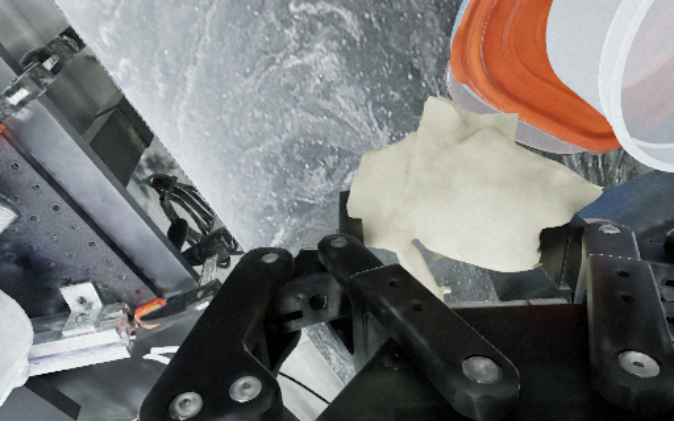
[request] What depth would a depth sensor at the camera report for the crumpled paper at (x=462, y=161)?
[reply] The crumpled paper at (x=462, y=161) lies at roughly 13.2 cm from the camera.
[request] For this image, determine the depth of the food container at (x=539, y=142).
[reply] In camera coordinates, the food container at (x=539, y=142) has a depth of 29.6 cm.
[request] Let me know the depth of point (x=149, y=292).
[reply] Looking through the camera, point (x=149, y=292) is about 51.3 cm away.
